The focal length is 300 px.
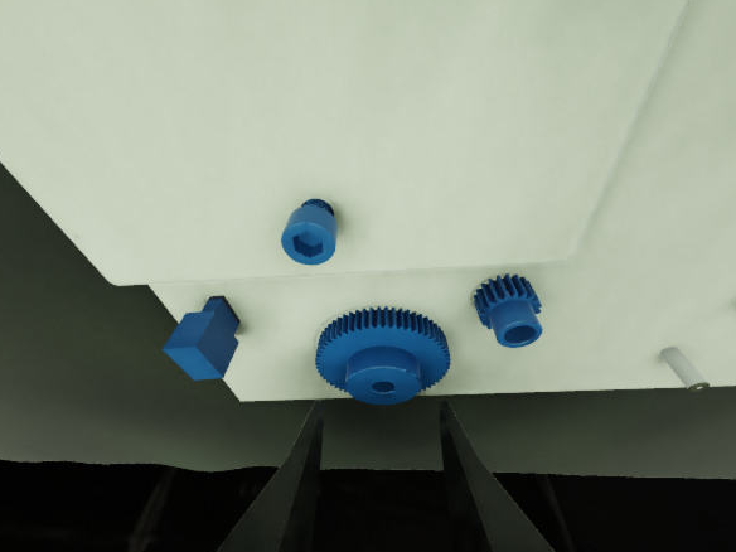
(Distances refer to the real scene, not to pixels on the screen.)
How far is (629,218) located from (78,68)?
0.15 metres

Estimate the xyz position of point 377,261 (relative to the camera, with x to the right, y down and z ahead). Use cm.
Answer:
(0.3, -0.5, 9.4)

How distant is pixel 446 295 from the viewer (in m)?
0.12

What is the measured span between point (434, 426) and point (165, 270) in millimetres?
205

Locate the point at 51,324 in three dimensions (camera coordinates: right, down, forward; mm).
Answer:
(-154, 23, 153)

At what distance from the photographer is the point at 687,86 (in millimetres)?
71

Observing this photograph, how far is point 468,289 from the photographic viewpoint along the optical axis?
0.12 metres

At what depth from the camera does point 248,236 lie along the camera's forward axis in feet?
0.29

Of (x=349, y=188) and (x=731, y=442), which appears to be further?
(x=731, y=442)

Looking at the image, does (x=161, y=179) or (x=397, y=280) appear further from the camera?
(x=397, y=280)

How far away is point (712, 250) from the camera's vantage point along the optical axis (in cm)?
10.4

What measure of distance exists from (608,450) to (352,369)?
0.866 ft

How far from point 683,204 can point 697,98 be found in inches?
1.34

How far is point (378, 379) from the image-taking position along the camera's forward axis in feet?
0.43

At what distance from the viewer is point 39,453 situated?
27.1 centimetres

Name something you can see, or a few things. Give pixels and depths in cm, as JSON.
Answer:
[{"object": "small blue fastener", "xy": [319, 242], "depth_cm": 7.7}, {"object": "small blue gear", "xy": [509, 314], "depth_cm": 10.5}]

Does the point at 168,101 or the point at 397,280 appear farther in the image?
the point at 397,280

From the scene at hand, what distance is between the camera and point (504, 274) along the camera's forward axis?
11.4 cm
